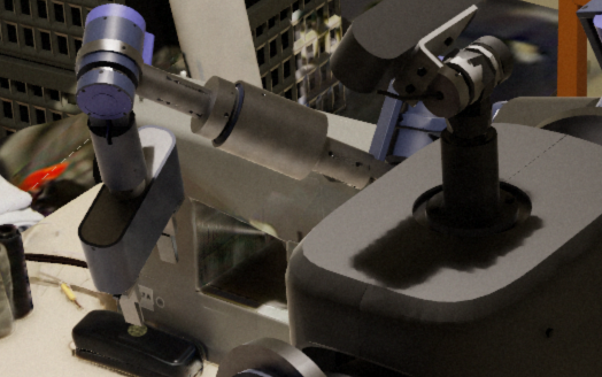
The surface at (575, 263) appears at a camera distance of 7.0 ft.
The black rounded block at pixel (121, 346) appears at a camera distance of 10.4 ft.
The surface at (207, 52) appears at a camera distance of 14.2 ft.
